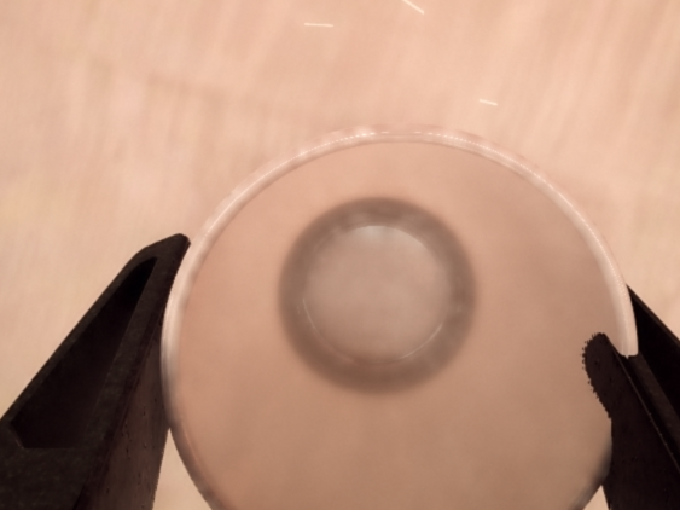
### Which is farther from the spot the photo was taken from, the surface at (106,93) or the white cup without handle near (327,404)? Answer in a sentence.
That's the surface at (106,93).

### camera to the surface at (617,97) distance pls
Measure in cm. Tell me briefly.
About 21.3 cm from the camera.

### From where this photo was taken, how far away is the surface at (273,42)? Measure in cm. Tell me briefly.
About 21.3 cm.

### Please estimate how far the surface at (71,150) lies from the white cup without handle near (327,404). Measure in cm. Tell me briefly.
Around 12.7 cm.

